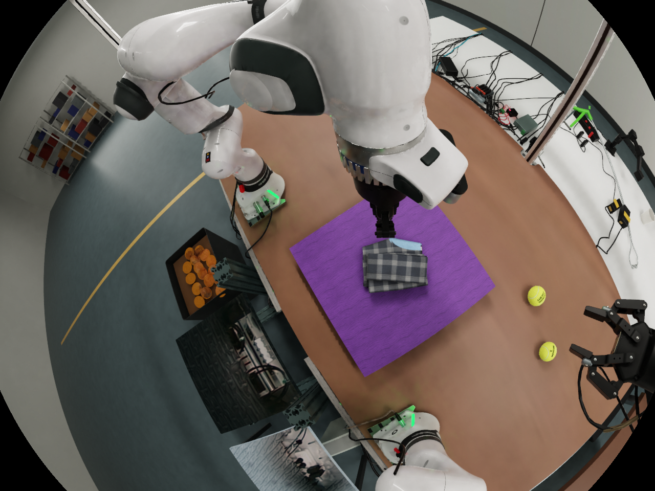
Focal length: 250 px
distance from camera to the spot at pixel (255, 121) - 113 cm
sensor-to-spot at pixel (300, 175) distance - 97 cm
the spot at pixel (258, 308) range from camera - 167 cm
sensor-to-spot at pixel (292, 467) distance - 91 cm
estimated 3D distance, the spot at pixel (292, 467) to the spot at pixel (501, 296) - 127 cm
